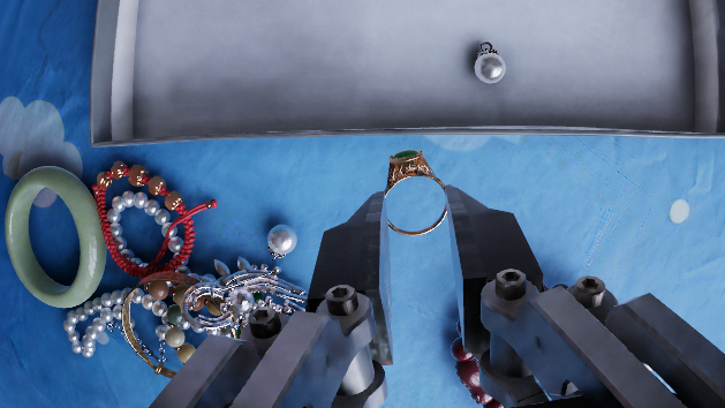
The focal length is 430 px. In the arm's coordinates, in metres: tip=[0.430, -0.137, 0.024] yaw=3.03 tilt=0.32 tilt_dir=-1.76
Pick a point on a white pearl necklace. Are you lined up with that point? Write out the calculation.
White pearl necklace: pixel (97, 306)
Spot straight below the gripper: (408, 183)
Gap right in the image: about -0.177 m
Gap up in the image: about -0.049 m
Image right, in the arm's axes = (cos(yaw), sin(yaw)) = (cos(3.03), sin(3.03)) = (-0.994, 0.111)
Image up, in the arm's axes = (-sin(yaw), cos(yaw)) = (-0.111, -0.994)
Move = gap right * image right + gap up * image up = -0.177 * (-0.994, 0.111) + (-0.049) * (-0.111, -0.994) = (0.181, 0.029) m
Goal = tip + move = (0.430, -0.137) + (0.181, 0.029) = (0.611, -0.108) m
Distance to move = sqrt(0.181^2 + 0.029^2) = 0.183 m
Lined up (within 0.02 m)? 0.183 >= 0.02, so no
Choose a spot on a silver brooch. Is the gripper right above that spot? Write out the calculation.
Silver brooch: pixel (254, 276)
Spot straight below the gripper: (408, 183)
Gap right in the image: about -0.075 m
Gap up in the image: about -0.035 m
Image right, in the arm's axes = (cos(yaw), sin(yaw)) = (cos(3.03), sin(3.03)) = (-0.994, 0.111)
Image up, in the arm's axes = (-sin(yaw), cos(yaw)) = (-0.111, -0.994)
Move = gap right * image right + gap up * image up = -0.075 * (-0.994, 0.111) + (-0.035) * (-0.111, -0.994) = (0.078, 0.026) m
Goal = tip + move = (0.430, -0.137) + (0.078, 0.026) = (0.508, -0.111) m
Distance to move = sqrt(0.078^2 + 0.026^2) = 0.082 m
Lined up (within 0.02 m)? 0.082 >= 0.02, so no
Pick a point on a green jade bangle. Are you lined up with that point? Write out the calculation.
Green jade bangle: pixel (88, 246)
Spot straight below the gripper: (408, 183)
Gap right in the image: about -0.165 m
Gap up in the image: about -0.013 m
Image right, in the arm's axes = (cos(yaw), sin(yaw)) = (cos(3.03), sin(3.03)) = (-0.994, 0.111)
Image up, in the arm's axes = (-sin(yaw), cos(yaw)) = (-0.111, -0.994)
Move = gap right * image right + gap up * image up = -0.165 * (-0.994, 0.111) + (-0.013) * (-0.111, -0.994) = (0.165, -0.005) m
Goal = tip + move = (0.430, -0.137) + (0.165, -0.005) = (0.595, -0.142) m
Distance to move = sqrt(0.165^2 + (-0.005)^2) = 0.165 m
Lined up (within 0.02 m)? 0.165 >= 0.02, so no
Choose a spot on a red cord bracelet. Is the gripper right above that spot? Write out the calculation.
Red cord bracelet: pixel (103, 183)
Spot straight below the gripper: (408, 183)
Gap right in the image: about -0.156 m
Gap up in the image: about 0.018 m
Image right, in the arm's axes = (cos(yaw), sin(yaw)) = (cos(3.03), sin(3.03)) = (-0.994, 0.111)
Image up, in the arm's axes = (-sin(yaw), cos(yaw)) = (-0.111, -0.994)
Move = gap right * image right + gap up * image up = -0.156 * (-0.994, 0.111) + 0.018 * (-0.111, -0.994) = (0.153, -0.035) m
Goal = tip + move = (0.430, -0.137) + (0.153, -0.035) = (0.583, -0.172) m
Distance to move = sqrt(0.153^2 + (-0.035)^2) = 0.157 m
Lined up (within 0.02 m)? 0.157 >= 0.02, so no
